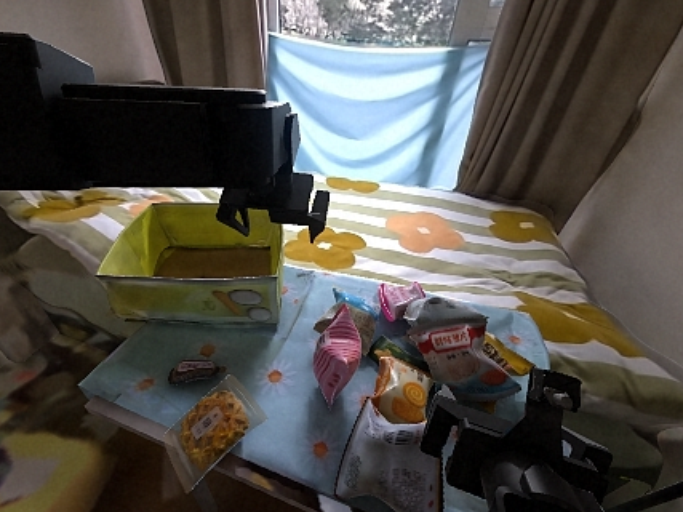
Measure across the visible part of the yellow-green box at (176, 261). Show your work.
Physical size ≈ 32.9 cm
Edge pixels: (104, 256), (282, 269)
Size in the image = sqrt((282 - 104)^2 + (269 - 256)^2) = 178 px
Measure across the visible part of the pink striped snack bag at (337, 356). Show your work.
Physical size ≈ 6.6 cm
Edge pixels: (317, 344), (356, 369)
Size in the image = sqrt((356 - 317)^2 + (369 - 344)^2) = 46 px
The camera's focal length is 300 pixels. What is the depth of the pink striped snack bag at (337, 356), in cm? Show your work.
Depth = focal length * physical size / size in the image = 300 * 6.6 / 46 = 43.0 cm
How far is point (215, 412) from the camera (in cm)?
42.2
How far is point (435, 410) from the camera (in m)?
0.292
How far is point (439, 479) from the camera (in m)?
0.359
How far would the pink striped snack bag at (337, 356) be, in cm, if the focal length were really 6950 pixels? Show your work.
Depth = focal length * physical size / size in the image = 6950 * 6.6 / 46 = 997.2 cm
